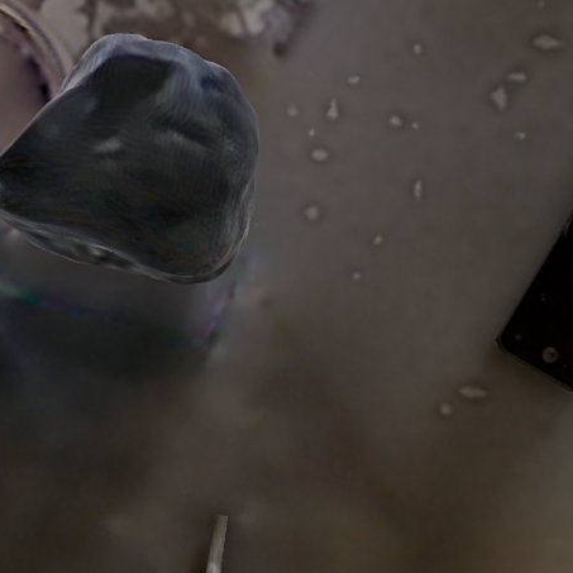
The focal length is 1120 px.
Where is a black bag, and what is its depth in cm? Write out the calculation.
Pixel: (95, 191)
Edges: (24, 127), (255, 185)
Size in the image = sqrt((255 - 24)^2 + (185 - 127)^2) = 238 px
True size ≈ 13.6 cm
Depth = focal length * true size / size in the image = 1120 * 13.6 / 238 = 64.0 cm
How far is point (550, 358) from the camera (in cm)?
76.6
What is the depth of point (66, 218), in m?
0.642
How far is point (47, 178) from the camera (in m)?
0.624
